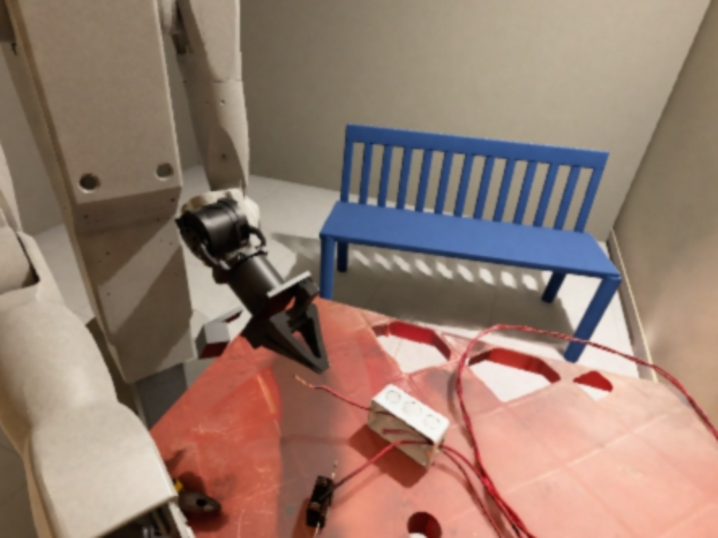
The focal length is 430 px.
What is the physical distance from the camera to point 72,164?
65.1cm

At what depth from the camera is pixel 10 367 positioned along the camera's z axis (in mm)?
403

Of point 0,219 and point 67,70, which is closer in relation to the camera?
point 0,219

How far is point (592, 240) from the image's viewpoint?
2024 millimetres

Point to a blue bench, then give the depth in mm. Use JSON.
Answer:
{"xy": [551, 251], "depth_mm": 1888}

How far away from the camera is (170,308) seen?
0.945m

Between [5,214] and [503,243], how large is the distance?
1.757 m

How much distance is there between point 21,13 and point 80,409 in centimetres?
51.7

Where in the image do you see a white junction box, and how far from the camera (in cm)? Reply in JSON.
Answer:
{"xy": [412, 410], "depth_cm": 60.1}

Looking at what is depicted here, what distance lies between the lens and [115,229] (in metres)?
0.793

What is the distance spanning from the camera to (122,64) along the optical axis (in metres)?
0.639

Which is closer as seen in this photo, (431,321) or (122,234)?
(122,234)

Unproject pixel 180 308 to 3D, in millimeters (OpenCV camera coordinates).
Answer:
(-410, 91, 961)

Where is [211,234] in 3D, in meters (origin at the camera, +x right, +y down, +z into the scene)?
(-0.173, -0.040, 0.493)

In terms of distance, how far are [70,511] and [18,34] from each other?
60.5cm

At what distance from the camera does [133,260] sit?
84.1 cm

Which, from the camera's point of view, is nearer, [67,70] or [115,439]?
[115,439]

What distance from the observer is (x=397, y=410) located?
598mm

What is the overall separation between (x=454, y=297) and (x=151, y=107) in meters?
1.874
